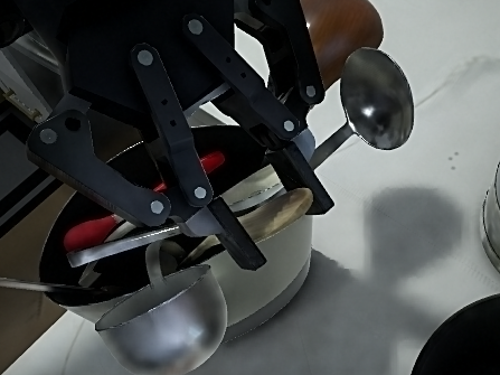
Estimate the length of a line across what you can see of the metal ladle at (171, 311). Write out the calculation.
Actual size ≈ 7.1 cm
Edges: (131, 372), (204, 264)
Size in pixels = √((204 − 131)² + (372 − 264)²) = 130 px
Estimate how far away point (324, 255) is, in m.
0.533
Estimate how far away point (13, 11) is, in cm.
27.7
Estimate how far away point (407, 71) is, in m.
0.629
